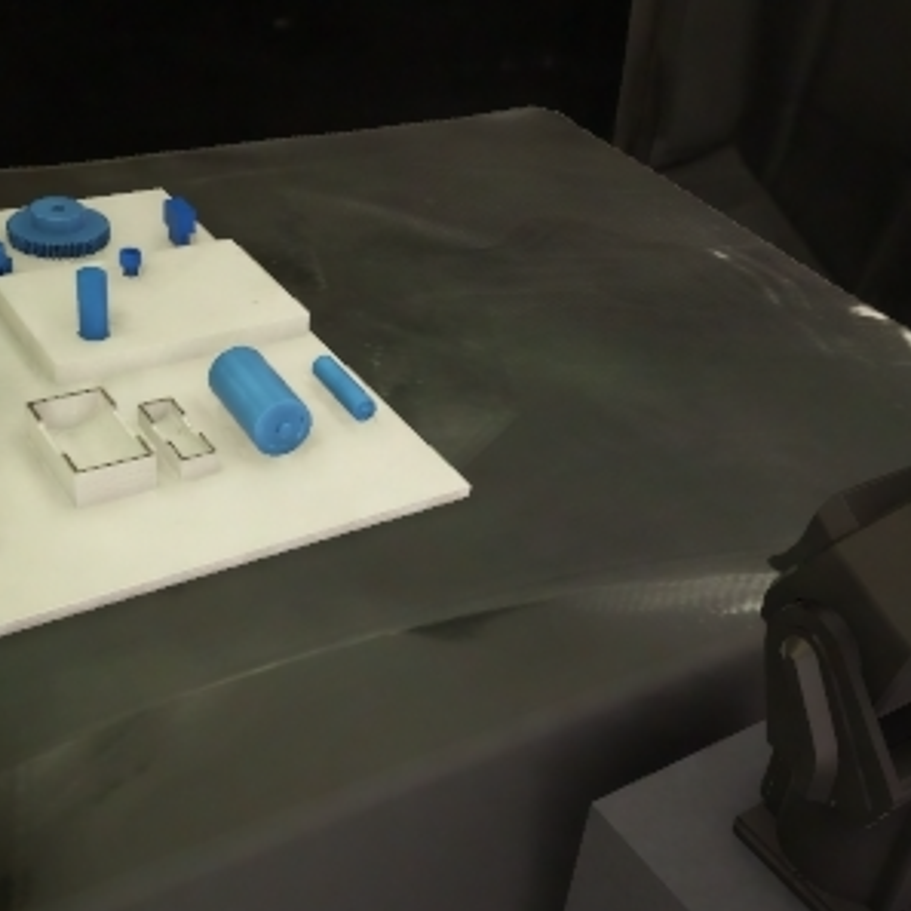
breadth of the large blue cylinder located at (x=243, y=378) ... 1.3 inches
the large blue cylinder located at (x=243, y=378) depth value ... 26.6 inches
